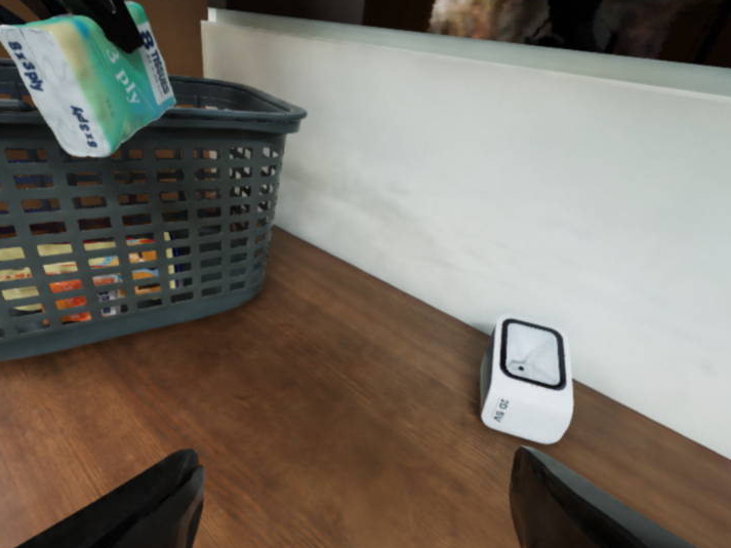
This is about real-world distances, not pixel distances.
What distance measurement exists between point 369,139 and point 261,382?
1.315 feet

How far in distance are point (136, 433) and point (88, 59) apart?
34.0 cm

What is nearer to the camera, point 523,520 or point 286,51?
point 523,520

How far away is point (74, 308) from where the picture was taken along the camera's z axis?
409 millimetres

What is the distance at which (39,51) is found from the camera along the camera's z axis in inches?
5.89

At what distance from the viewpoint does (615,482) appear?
1.317 ft

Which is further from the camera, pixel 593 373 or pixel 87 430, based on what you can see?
pixel 593 373

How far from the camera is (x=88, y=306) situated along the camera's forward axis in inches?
16.42

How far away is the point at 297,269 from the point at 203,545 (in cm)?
44.2

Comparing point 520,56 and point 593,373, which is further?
point 593,373

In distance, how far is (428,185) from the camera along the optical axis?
1.888 feet

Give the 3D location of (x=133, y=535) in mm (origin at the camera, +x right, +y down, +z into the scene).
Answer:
(-32, 36, 52)

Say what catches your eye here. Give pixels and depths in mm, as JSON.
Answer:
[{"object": "white barcode scanner", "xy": [539, 358], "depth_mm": 469}, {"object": "green tissue pack", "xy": [79, 76], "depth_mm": 156}, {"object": "grey plastic basket", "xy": [2, 126], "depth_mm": 299}]

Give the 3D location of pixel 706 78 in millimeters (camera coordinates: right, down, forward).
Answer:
(341, -195, 382)

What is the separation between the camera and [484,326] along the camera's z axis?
595 mm

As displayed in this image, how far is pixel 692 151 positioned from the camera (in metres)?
0.385

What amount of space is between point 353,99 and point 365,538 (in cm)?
57.5

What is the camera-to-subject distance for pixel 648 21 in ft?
1.315
